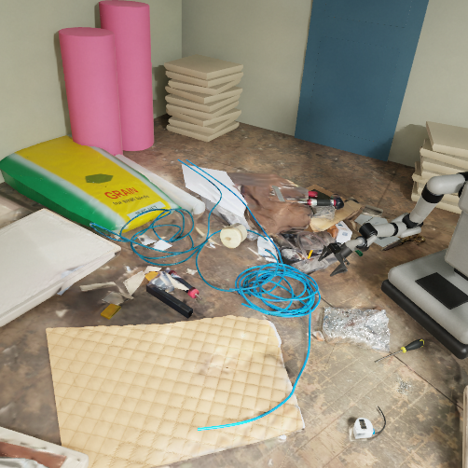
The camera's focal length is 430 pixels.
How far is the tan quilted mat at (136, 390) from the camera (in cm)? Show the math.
True size ~ 84.7 cm
Edge pixels: (56, 406), (283, 361)
Size in the image = sqrt((283 - 56)**2 + (406 - 361)**2) = 231 px
Distance = focal length * true size / size in the image = 430 * 84.7 / 231 = 157.7 cm
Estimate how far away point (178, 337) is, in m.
1.835
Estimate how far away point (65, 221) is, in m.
2.389
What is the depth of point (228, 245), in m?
2.415
